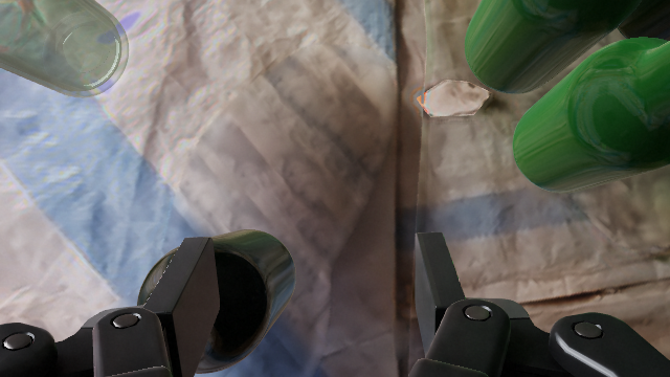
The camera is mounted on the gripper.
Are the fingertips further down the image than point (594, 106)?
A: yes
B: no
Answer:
A
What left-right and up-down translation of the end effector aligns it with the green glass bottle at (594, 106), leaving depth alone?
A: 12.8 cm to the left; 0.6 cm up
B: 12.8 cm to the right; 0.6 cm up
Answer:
B
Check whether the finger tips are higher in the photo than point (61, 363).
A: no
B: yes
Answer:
B
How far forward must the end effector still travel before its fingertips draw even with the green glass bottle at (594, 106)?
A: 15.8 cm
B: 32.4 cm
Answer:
A
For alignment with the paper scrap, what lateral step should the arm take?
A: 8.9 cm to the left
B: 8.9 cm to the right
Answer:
B
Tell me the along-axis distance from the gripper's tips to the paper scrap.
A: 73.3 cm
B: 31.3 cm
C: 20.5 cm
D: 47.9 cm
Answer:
B
